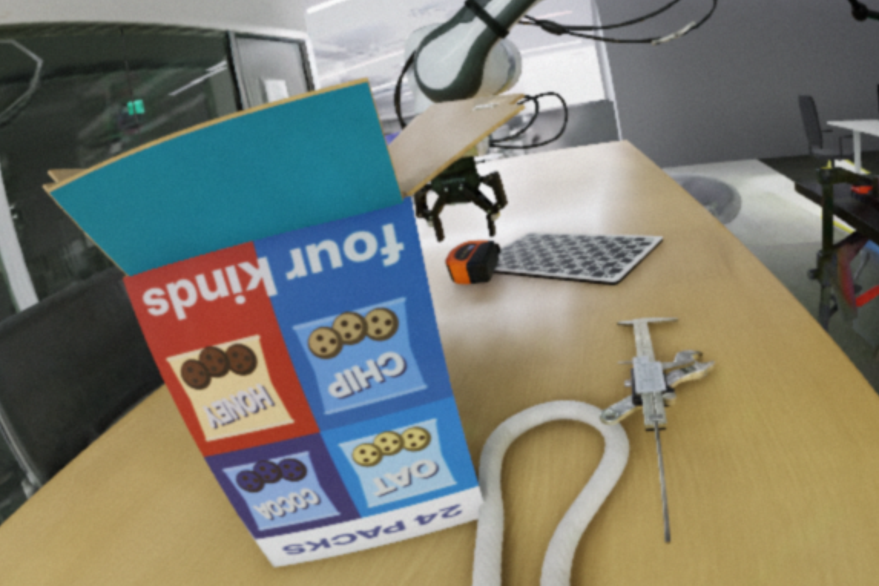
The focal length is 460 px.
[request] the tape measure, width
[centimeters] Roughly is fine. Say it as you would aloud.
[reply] Nine centimetres
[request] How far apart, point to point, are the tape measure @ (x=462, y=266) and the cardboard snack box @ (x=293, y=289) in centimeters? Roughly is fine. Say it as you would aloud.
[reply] Fifty-two centimetres
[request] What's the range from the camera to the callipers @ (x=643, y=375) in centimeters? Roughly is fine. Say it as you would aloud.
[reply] Thirty-seven centimetres
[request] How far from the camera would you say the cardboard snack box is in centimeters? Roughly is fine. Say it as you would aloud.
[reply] Twenty-two centimetres
